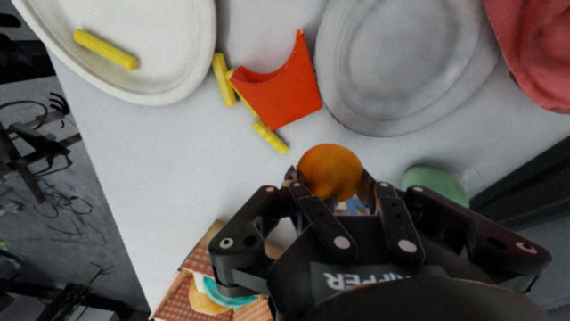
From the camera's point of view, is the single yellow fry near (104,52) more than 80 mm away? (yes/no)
Yes

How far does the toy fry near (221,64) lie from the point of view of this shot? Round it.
18 cm

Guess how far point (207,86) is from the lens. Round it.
20 cm

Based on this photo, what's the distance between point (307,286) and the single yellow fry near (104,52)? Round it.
27 cm

